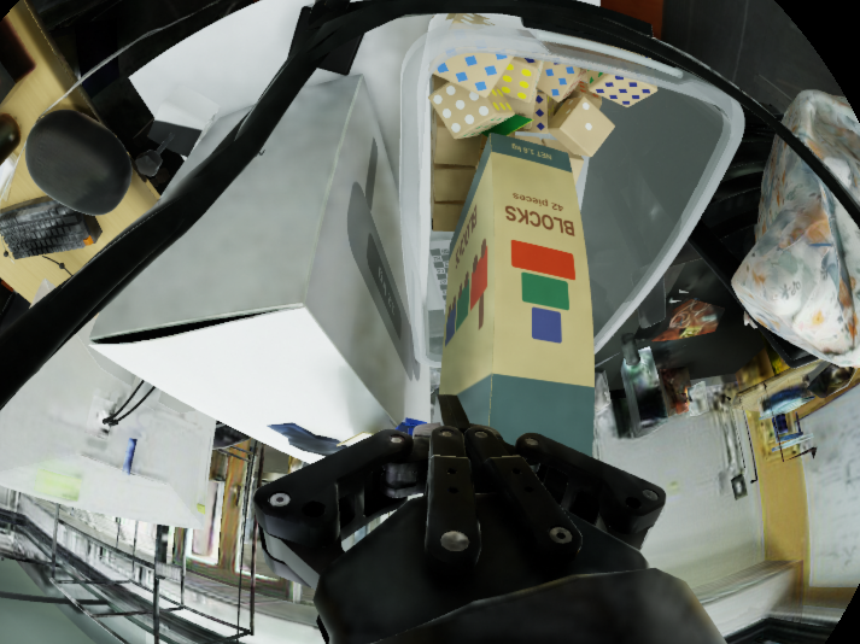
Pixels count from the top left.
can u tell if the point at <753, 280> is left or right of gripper right
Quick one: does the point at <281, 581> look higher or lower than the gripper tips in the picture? lower
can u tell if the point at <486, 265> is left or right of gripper right
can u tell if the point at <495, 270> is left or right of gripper right
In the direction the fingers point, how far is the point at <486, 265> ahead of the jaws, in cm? 14 cm
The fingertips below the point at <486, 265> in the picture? yes
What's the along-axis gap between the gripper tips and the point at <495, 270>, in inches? 4 in
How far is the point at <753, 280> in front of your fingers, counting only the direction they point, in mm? 63 mm
